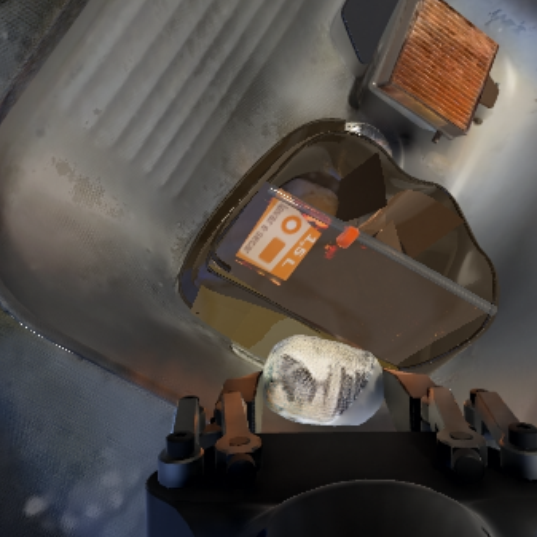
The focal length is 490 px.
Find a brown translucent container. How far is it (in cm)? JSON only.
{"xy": [418, 266], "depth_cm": 35.5}
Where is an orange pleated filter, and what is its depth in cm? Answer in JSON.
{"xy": [453, 59], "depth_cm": 48.8}
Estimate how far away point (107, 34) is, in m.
0.303
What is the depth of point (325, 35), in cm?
51.2
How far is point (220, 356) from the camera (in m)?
0.406
